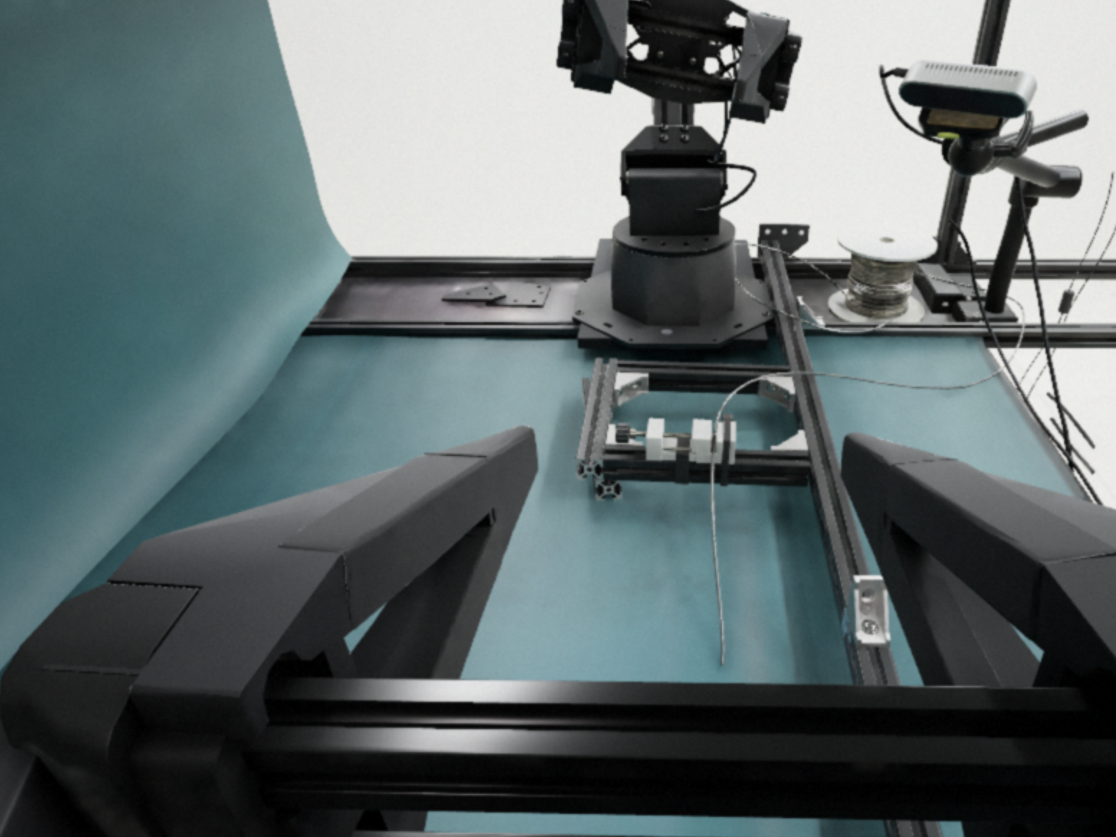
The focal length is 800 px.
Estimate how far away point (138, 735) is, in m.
0.08
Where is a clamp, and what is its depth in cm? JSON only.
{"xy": [686, 452], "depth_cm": 57.7}
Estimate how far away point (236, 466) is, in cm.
63.9
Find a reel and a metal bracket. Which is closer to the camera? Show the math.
Reel: pixel (886, 263), depth ≈ 82.6 cm
Metal bracket: pixel (860, 614), depth ≈ 45.6 cm
Comparison: 45.6 < 82.6
Closer: metal bracket
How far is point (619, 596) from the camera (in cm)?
52.3
